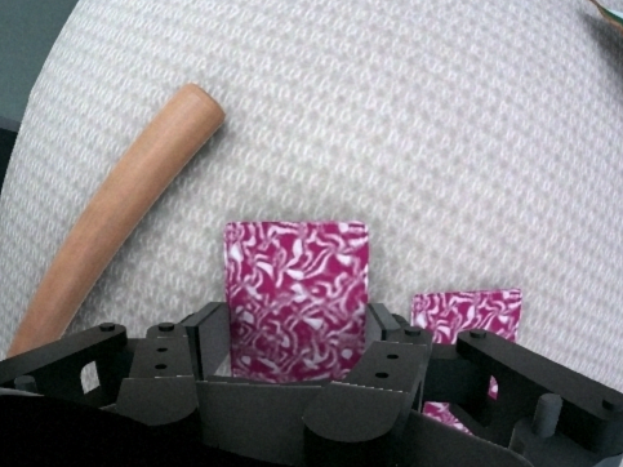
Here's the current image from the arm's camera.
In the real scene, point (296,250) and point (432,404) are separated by 10.7 cm, point to point.
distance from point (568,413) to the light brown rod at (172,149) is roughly 15.2 cm
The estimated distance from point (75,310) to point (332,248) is 13.7 cm.
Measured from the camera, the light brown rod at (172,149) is 13.1 cm away.
